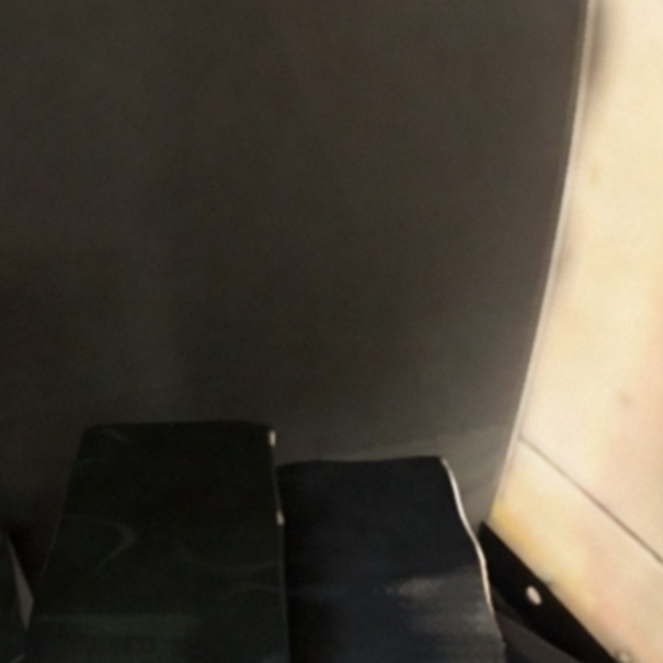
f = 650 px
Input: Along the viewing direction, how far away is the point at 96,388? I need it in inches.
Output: Approx. 6.1 inches
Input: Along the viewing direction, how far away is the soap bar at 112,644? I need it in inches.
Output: Approx. 2.9 inches
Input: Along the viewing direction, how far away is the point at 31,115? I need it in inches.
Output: Approx. 4.6 inches
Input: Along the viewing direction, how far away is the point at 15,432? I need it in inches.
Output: Approx. 5.8 inches
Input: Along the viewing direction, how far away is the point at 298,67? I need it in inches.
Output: Approx. 5.6 inches
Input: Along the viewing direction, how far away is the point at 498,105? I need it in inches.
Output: Approx. 6.9 inches
